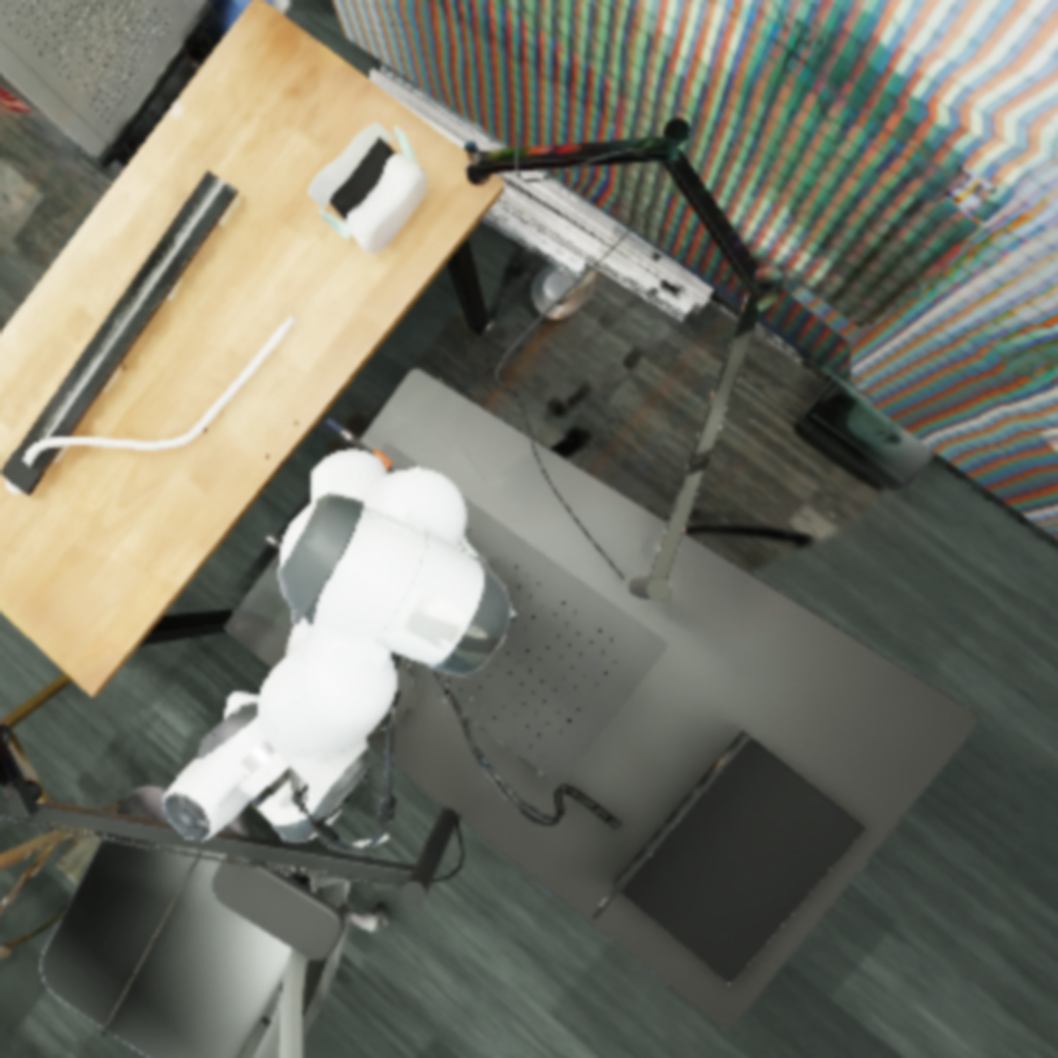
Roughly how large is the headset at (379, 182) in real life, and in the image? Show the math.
True size ≈ 18.8 cm
Edges: (333, 229), (411, 151)
Size in pixels = √((411 - 333)² + (229 - 151)²) = 110 px
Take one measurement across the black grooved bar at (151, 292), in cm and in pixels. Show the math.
True size ≈ 68.3 cm
Edges: (14, 492), (227, 182)
Size in pixels = √((227 - 14)² + (492 - 182)²) = 376 px
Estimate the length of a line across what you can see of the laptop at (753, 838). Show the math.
True size ≈ 34.0 cm
Edges: (672, 935), (805, 778)
Size in pixels = √((805 - 672)² + (935 - 778)²) = 206 px
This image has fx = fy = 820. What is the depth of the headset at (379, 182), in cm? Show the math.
Distance = focal length × true size / size in pixels = 820 × 18.8 / 110 = 140.1 cm
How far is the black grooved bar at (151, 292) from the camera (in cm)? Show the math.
Distance = focal length × true size / size in pixels = 820 × 68.3 / 376 = 149.0 cm
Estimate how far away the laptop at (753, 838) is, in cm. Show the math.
Distance = focal length × true size / size in pixels = 820 × 34.0 / 206 = 135.3 cm
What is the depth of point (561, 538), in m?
1.411
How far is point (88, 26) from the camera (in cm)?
189.4
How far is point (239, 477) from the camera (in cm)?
149.9
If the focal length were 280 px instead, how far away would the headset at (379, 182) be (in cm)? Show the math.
Distance = focal length × true size / size in pixels = 280 × 18.8 / 110 = 47.9 cm
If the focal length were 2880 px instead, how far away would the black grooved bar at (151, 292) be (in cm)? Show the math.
Distance = focal length × true size / size in pixels = 2880 × 68.3 / 376 = 523.1 cm
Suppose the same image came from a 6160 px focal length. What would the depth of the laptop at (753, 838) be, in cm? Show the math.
Distance = focal length × true size / size in pixels = 6160 × 34.0 / 206 = 1016.7 cm
